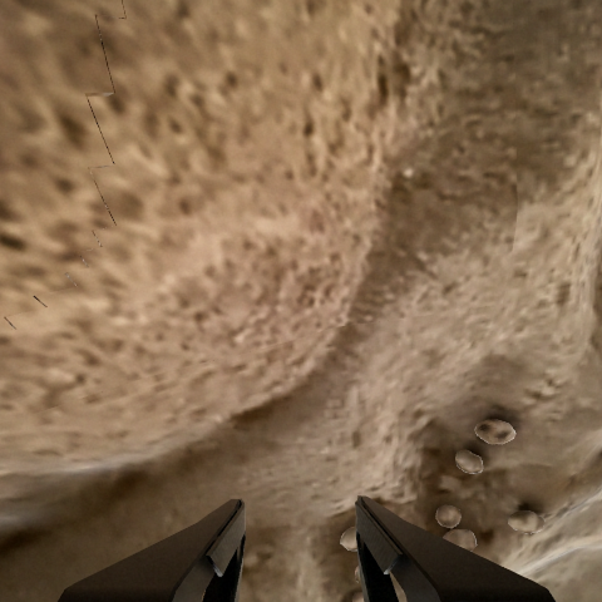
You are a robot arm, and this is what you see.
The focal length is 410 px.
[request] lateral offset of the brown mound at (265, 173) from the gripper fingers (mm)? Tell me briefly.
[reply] Just about 15 millimeters to the left.
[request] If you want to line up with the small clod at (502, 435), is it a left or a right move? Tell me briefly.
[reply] Right, I think.
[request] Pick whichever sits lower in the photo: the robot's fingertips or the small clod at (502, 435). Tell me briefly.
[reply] The robot's fingertips are lower in the photo.
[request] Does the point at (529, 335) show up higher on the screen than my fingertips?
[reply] Yes.
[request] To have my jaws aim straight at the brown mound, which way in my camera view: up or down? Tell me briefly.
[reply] Up from the camera's view.
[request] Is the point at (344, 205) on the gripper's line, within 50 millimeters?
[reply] No.
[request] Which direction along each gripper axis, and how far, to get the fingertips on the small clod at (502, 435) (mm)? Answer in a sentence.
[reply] You'd move 139 millimeters to the right, 26 millimeters down and 129 millimeters forward.
